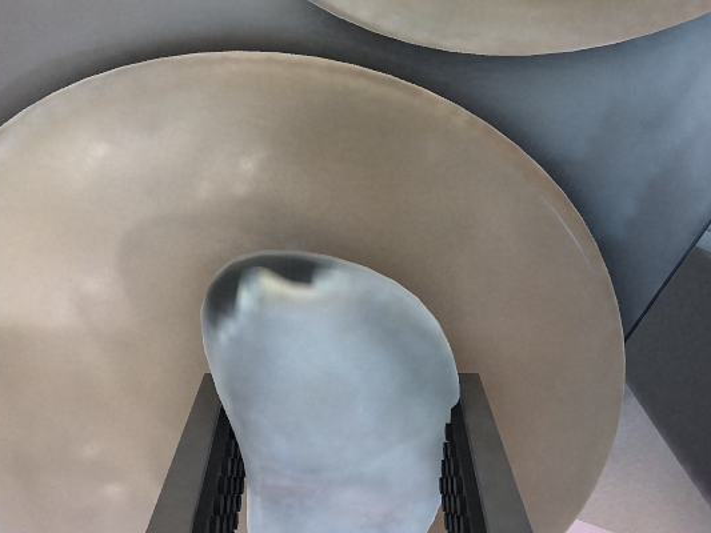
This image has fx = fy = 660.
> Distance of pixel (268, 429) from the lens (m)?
0.111
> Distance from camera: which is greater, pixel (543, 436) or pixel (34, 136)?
pixel (543, 436)
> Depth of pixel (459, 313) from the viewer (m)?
0.133
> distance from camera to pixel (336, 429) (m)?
0.114
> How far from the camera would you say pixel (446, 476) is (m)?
0.122
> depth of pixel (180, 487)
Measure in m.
0.103
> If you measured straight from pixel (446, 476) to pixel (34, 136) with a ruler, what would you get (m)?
0.096
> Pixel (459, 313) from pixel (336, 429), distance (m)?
0.036
